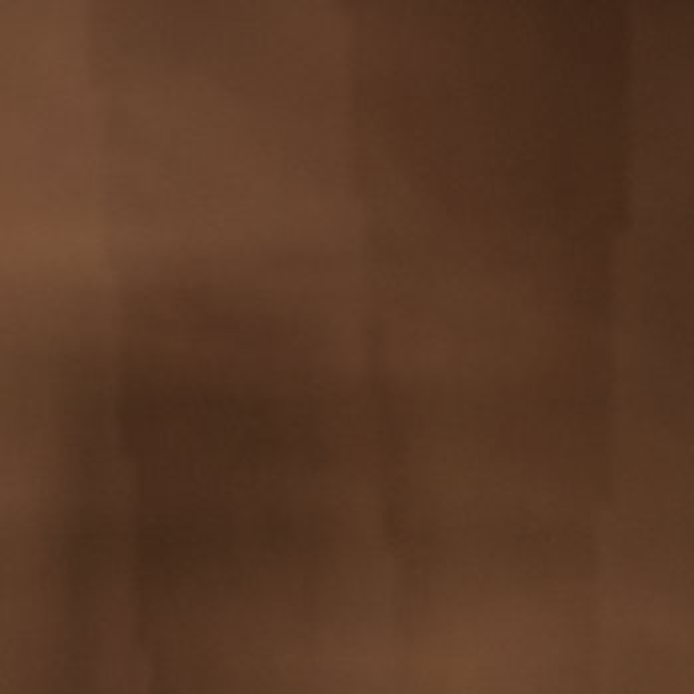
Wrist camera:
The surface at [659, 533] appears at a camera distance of 3.0 inches.
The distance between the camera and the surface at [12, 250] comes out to 2.5 inches.
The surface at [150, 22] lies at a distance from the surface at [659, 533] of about 2.5 inches.
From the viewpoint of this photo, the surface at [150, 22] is 2.4 inches away.
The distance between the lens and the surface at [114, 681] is 2.9 inches.
